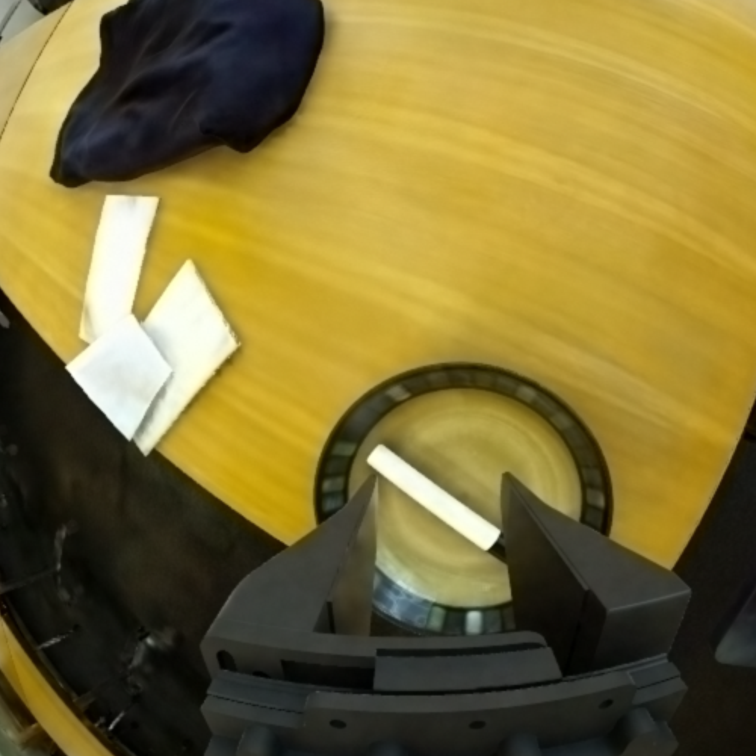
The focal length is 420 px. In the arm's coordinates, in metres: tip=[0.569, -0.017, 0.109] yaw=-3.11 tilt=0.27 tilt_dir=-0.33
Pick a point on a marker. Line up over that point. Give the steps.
Marker: pixel (464, 522)
Spot straight below the gripper: (481, 420)
Offset right in the picture ≈ -0.007 m
Offset up in the picture ≈ -0.068 m
Picture right, in the arm's axes = (cos(yaw), sin(yaw)) = (cos(-3.11), sin(-3.11)) = (-1.000, -0.032)
Picture up, in the arm's axes = (-sin(yaw), cos(yaw)) = (0.032, -1.000)
Move = offset right · picture right + offset up · picture up = -0.007 · (-1.000, -0.032) + (-0.068) · (0.032, -1.000) = (0.005, 0.068) m
Target = tip + move = (0.569, -0.017) + (0.005, 0.068) = (0.574, 0.051) m
Distance to move = √(0.005² + 0.068²) = 0.068 m
Lined up before the move (within 0.02 m)? 0.068 ≥ 0.02, so no
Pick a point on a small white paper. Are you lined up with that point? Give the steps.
Small white paper: pixel (126, 371)
Spot straight below the gripper: (481, 420)
Offset right in the picture ≈ -0.364 m
Offset up in the picture ≈ 0.031 m
Picture right, in the arm's axes = (cos(yaw), sin(yaw)) = (cos(-3.11), sin(-3.11)) = (-1.000, -0.032)
Picture up, in the arm's axes = (-sin(yaw), cos(yaw)) = (0.032, -1.000)
Move = offset right · picture right + offset up · picture up = -0.364 · (-1.000, -0.032) + 0.031 · (0.032, -1.000) = (0.365, -0.019) m
Target = tip + move = (0.569, -0.017) + (0.365, -0.019) = (0.934, -0.036) m
Distance to move = √(0.365² + (-0.019)²) = 0.365 m
Lined up (within 0.02 m)? 0.365 ≥ 0.02, so no
